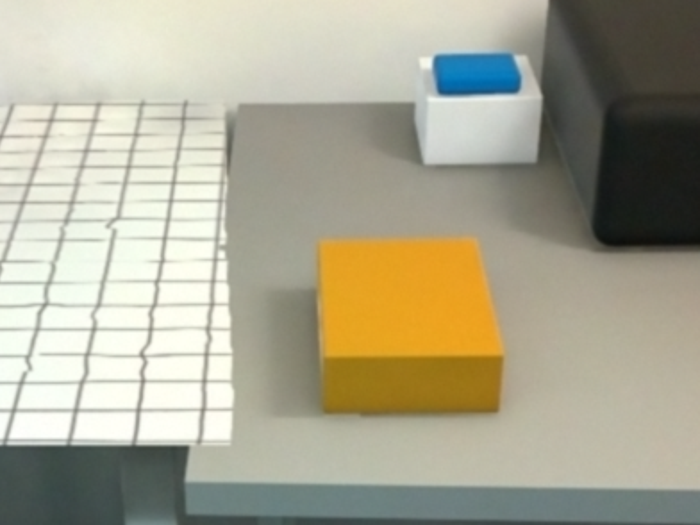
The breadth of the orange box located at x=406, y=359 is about 0.13 m.
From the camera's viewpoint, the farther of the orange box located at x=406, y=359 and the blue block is the blue block.
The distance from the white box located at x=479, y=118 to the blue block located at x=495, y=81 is 0.04 m.
